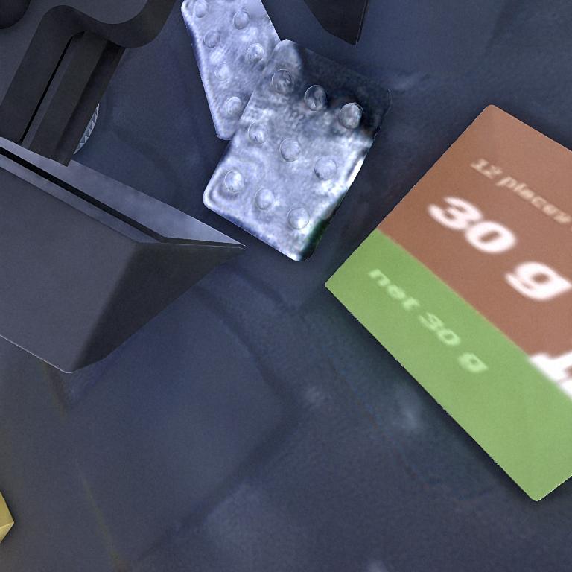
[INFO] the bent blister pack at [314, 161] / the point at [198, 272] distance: 3 inches
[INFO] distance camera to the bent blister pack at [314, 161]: 5 inches
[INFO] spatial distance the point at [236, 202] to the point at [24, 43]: 4 inches
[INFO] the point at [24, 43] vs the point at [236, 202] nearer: the point at [24, 43]
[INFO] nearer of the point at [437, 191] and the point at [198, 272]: the point at [198, 272]
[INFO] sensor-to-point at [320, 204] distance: 5 inches
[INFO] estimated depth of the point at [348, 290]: 5 inches
